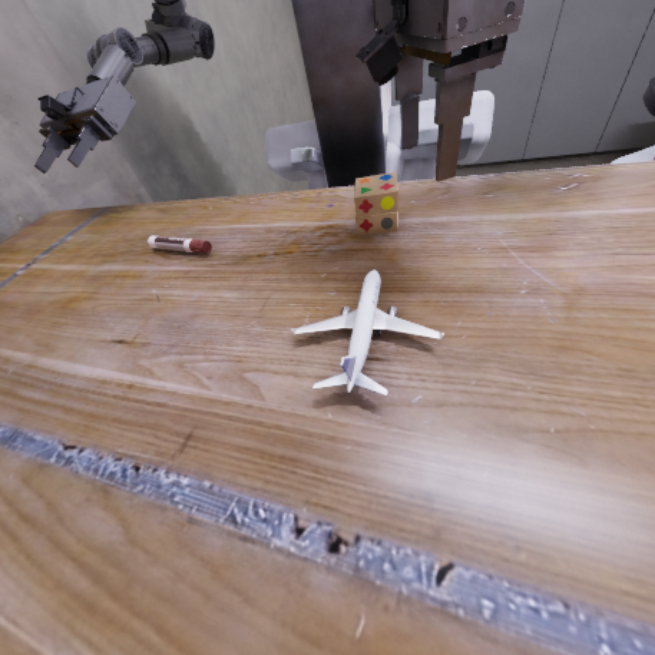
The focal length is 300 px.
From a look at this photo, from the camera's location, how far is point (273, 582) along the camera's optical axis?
0.163 meters

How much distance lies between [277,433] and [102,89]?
0.660 meters

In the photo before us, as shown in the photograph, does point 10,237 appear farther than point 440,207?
Yes

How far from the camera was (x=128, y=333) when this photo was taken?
0.350 metres

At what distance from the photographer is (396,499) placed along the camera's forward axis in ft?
0.588

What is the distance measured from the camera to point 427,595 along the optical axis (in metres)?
0.148

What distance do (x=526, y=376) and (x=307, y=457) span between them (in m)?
0.168

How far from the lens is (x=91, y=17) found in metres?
0.823

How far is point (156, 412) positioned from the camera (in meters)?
0.262

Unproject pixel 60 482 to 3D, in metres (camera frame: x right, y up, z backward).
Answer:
(-0.217, -0.126, -0.234)

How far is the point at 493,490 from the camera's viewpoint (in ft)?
0.566

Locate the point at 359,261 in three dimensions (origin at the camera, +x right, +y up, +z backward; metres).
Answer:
(0.036, 0.075, -0.350)

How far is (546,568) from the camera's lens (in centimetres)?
14.6

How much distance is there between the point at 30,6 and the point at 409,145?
3.342ft

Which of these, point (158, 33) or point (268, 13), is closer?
point (158, 33)

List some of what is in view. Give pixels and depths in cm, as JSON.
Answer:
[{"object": "toy cube", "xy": [380, 218], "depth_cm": 36.4}, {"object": "toy airplane", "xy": [360, 318], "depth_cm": 25.5}]

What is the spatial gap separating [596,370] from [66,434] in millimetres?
435

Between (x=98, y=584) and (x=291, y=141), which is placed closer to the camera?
(x=98, y=584)
